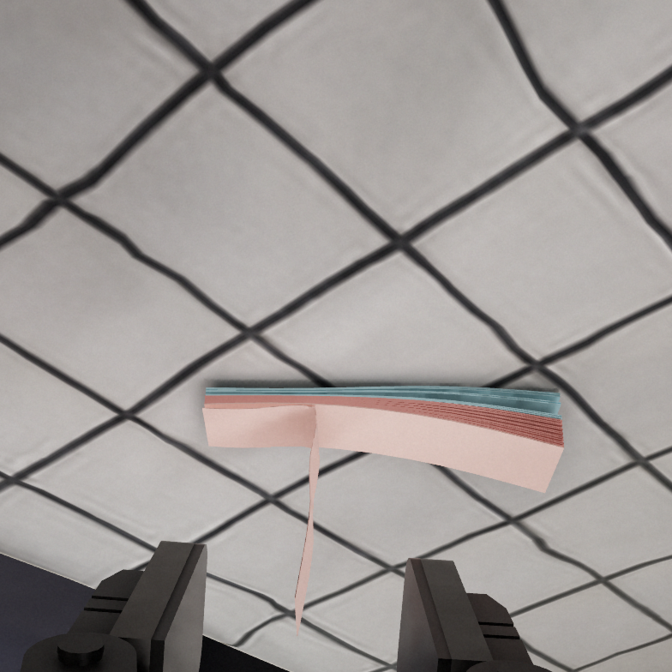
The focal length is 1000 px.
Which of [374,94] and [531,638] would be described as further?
[531,638]

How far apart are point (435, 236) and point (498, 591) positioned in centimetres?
14.1

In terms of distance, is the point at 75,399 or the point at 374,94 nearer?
the point at 374,94

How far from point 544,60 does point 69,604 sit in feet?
1.181

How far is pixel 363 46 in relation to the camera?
0.506 ft

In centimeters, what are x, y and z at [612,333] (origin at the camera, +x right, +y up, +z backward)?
(5.6, 0.0, -20.4)

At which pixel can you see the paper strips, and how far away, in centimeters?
(453, 424), 20.9 centimeters

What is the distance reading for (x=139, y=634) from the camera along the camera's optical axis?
0.118 meters

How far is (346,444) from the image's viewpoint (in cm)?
22.1

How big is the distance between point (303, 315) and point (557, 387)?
60mm

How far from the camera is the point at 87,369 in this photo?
208mm

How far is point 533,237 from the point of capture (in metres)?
0.183

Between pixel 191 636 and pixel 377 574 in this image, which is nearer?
pixel 191 636

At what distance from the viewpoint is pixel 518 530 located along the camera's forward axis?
25.9 centimetres

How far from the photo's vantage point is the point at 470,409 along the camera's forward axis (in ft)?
0.691

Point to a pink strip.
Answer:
[266,429]

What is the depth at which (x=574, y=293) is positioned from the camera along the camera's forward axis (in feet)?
0.638

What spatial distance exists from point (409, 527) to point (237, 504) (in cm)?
4.5

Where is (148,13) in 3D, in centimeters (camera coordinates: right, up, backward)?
(-2.8, 4.8, -14.8)
